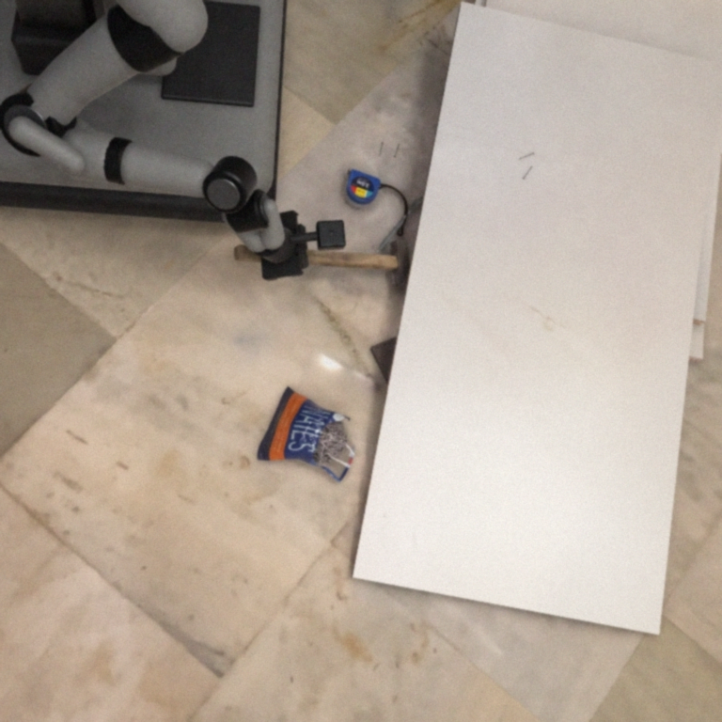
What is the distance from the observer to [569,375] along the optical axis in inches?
58.68

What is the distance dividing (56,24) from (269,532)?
2.792 feet

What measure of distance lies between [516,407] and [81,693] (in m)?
0.817

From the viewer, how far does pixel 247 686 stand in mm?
1332

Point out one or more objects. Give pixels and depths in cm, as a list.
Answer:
- wooden handle [402,260]: 154.3 cm
- blue tape measure [366,195]: 159.0 cm
- blue nail packet [325,431]: 146.1 cm
- large white board [488,360]: 148.2 cm

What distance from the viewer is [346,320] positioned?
1543 mm

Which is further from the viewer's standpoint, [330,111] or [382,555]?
[330,111]

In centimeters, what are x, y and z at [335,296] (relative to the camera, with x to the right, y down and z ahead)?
(-4.6, -11.5, 155.5)

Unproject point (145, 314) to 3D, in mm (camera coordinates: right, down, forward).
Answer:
(-372, -80, 1500)

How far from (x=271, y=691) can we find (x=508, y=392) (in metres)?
0.612

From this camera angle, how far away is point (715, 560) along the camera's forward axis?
58.65 inches

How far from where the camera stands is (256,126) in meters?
1.414

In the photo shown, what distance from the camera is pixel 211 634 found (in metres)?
1.350

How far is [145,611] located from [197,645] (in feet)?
0.318

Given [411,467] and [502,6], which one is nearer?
[411,467]

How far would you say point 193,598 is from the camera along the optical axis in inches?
53.65

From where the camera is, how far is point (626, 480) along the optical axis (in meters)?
1.461
